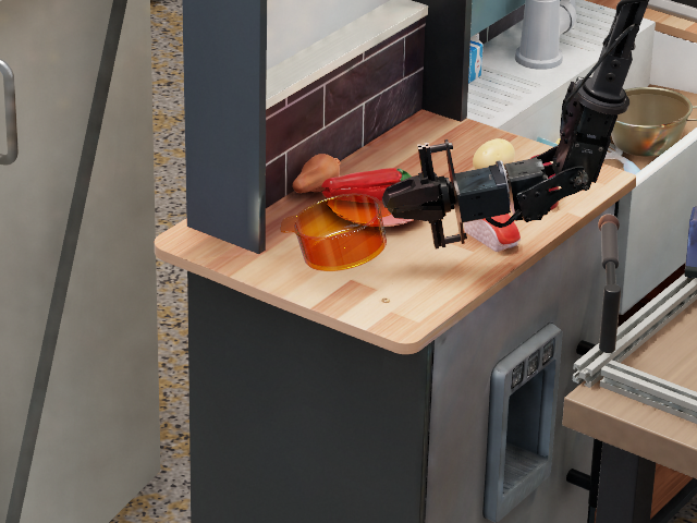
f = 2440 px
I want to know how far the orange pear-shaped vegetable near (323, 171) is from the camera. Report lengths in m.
2.3
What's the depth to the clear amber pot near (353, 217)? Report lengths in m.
2.2
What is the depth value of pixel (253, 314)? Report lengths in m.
2.2
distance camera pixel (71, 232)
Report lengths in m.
2.5
